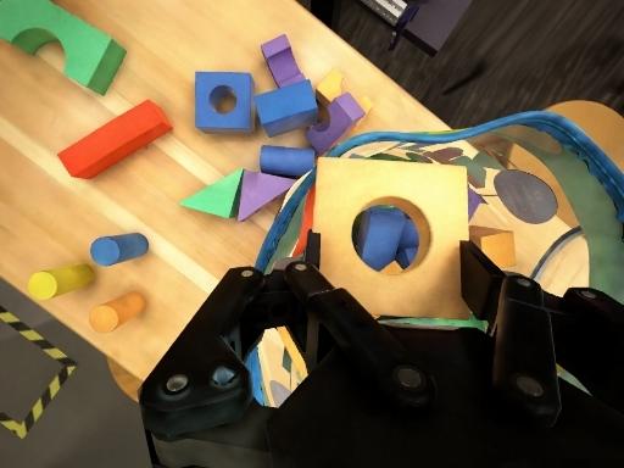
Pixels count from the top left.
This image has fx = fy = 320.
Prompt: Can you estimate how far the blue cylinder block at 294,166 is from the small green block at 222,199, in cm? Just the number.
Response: 11.0

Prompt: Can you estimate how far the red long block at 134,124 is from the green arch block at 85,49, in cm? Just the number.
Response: 11.8

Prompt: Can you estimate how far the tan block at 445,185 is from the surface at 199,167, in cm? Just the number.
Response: 40.8

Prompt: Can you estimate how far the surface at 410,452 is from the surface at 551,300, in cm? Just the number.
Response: 8.7

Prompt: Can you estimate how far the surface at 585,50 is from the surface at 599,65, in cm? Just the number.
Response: 9.1

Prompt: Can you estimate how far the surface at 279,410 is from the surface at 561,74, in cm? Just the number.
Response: 197.2

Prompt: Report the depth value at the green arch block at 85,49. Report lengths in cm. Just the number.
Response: 43.4

